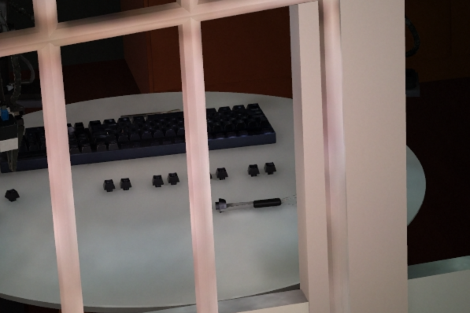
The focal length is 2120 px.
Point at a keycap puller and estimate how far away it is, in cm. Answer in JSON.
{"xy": [250, 204], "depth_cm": 315.3}
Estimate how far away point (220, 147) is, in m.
3.38
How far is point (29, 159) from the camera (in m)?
3.34
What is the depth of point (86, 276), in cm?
298.0
